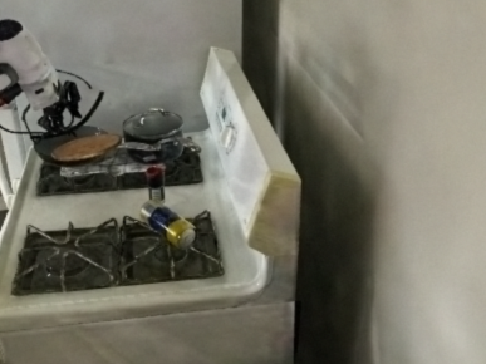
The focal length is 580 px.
est. distance the dark grey saucepan seen at (x=168, y=143) to the glass lid seen at (x=173, y=123) (m) = 0.06
distance camera to the glass lid seen at (x=173, y=123) (m) = 1.55
the glass lid seen at (x=173, y=123) span (m) = 0.16
